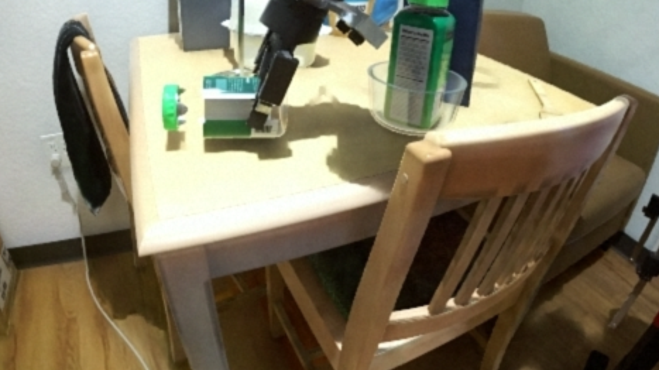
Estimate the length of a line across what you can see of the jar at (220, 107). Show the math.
Real span ≈ 13.8 cm
Edge pixels: (176, 107), (287, 107)
Span in the image = 287 - 176 = 111 px
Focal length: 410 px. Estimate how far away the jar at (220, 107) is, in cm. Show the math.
Distance = focal length · real span / span in the image = 410 · 13.8 / 111 = 51.0 cm
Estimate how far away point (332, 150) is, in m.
0.530
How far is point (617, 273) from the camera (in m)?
1.298
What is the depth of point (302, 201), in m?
0.427
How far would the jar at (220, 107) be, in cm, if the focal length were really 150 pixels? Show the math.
Distance = focal length · real span / span in the image = 150 · 13.8 / 111 = 18.6 cm
